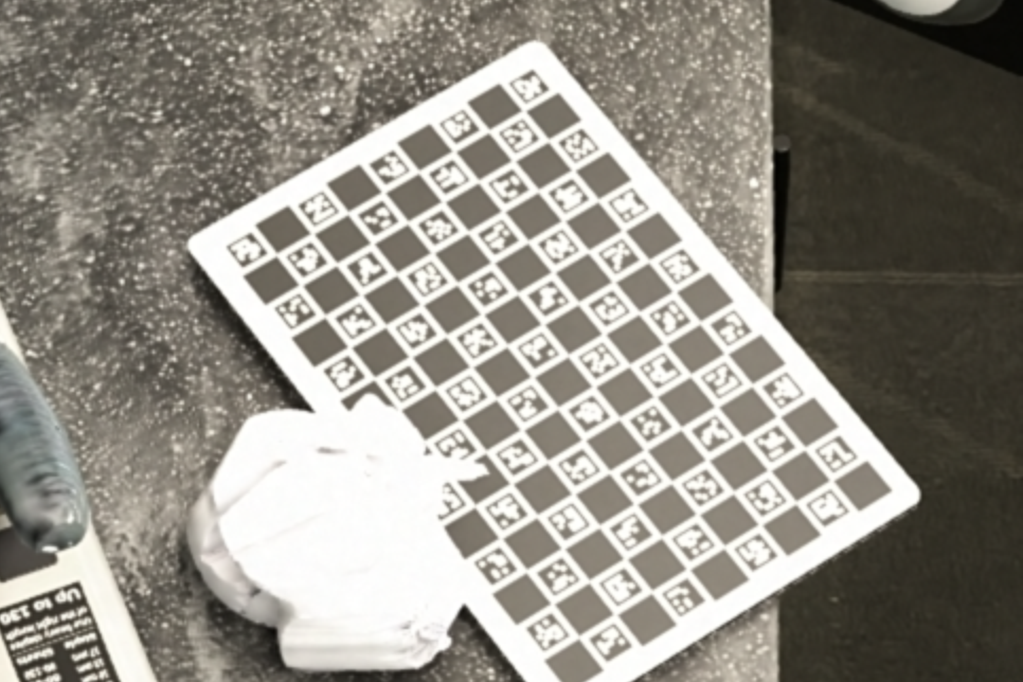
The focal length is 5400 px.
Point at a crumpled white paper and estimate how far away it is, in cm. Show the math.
Position in the image: (363, 560)
Opposite edges: (222, 461), (457, 612)
Apparent size = sqrt((457 - 222)**2 + (612 - 461)**2) = 279 px
True size ~ 12.4 cm
Distance from the camera = focal length * true size / apparent size = 5400 * 12.4 / 279 = 240.0 cm
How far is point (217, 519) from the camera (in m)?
2.383
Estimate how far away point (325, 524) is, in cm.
233.8
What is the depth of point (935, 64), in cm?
359.1
